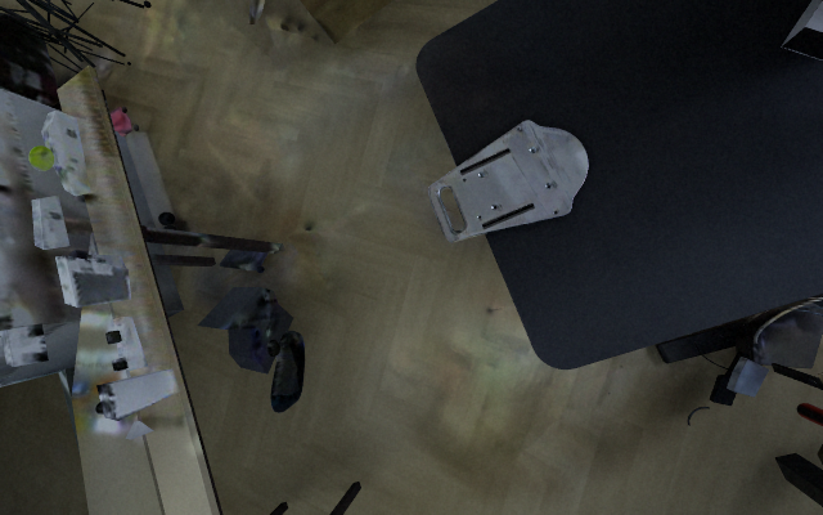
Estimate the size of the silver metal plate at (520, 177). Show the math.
Real size ≈ 28.3 cm
Opposite edges: (429, 195), (587, 158)
Apparent size = √((587 - 429)² + (195 - 158)²) = 162 px
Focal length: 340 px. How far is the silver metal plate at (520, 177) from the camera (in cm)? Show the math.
Depth = focal length · real size / apparent size = 340 · 28.3 / 162 = 59.4 cm
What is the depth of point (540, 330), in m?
0.62
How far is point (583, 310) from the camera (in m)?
0.60
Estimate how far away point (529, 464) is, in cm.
129.2
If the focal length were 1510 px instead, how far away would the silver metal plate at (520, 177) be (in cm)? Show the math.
Depth = focal length · real size / apparent size = 1510 · 28.3 / 162 = 263.8 cm
